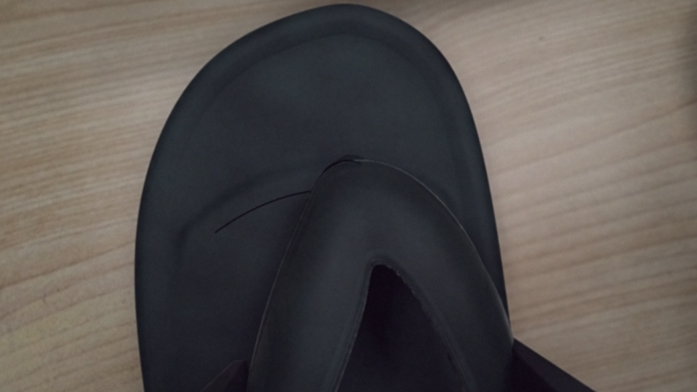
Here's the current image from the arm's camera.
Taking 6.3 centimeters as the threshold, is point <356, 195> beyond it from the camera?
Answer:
yep
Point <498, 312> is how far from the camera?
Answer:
roughly 9.4 centimeters
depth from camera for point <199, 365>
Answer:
roughly 13.3 centimeters
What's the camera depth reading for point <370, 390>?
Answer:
roughly 13.1 centimeters
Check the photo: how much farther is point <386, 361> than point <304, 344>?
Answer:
roughly 4.2 centimeters
